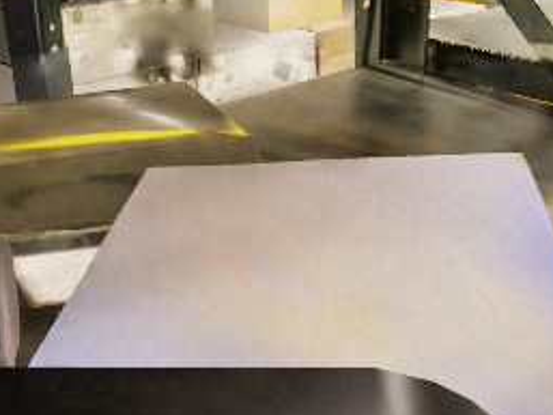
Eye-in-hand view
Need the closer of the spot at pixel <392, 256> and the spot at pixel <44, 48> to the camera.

the spot at pixel <392, 256>

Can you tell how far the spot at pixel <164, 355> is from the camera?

9.6 cm

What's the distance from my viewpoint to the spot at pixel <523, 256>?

11.0 cm

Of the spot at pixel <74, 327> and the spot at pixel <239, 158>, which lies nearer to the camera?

the spot at pixel <74, 327>

